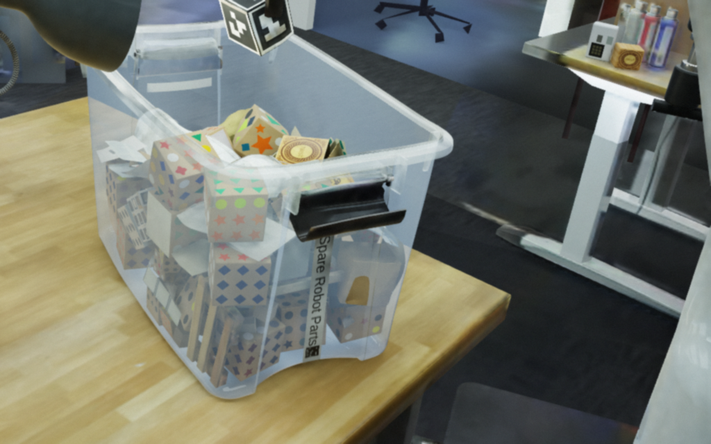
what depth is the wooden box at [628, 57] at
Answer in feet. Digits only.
7.8
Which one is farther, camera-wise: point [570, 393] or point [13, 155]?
point [570, 393]
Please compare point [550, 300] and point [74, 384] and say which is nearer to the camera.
point [74, 384]
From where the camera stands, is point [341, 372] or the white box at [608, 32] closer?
point [341, 372]
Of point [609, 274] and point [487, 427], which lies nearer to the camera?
point [487, 427]
